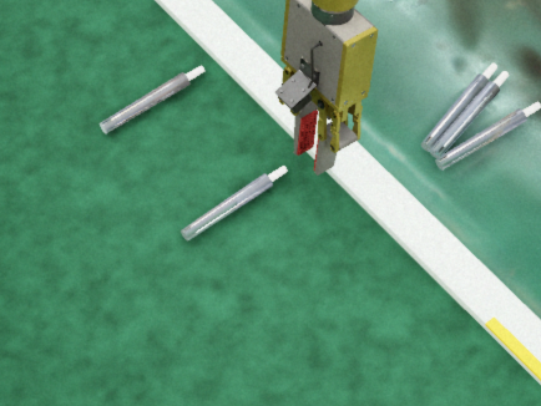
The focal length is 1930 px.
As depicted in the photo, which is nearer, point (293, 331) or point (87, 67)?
point (293, 331)

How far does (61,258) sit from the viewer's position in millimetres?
2025

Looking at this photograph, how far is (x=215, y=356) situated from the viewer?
1.938m

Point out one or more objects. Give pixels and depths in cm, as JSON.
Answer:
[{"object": "clear tube", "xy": [484, 140], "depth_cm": 204.6}]

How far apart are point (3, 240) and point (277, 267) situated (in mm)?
295

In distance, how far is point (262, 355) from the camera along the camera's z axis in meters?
1.934

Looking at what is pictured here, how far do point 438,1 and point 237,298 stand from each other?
445 mm

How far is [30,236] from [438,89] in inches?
18.48

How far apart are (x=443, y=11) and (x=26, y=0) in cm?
48.2

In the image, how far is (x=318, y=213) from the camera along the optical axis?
6.659 ft

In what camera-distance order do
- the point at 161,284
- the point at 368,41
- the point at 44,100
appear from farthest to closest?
the point at 44,100 > the point at 161,284 > the point at 368,41

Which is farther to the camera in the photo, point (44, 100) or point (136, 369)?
point (44, 100)

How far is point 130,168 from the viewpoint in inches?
82.13

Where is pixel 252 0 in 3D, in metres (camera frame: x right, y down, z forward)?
(-0.021, -0.231, 2.207)

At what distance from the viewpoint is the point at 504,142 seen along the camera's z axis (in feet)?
6.751

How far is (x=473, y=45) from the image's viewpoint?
2.140m

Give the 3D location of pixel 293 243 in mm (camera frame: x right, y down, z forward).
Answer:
(24, 42, 2010)

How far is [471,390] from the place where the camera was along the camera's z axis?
188.9cm
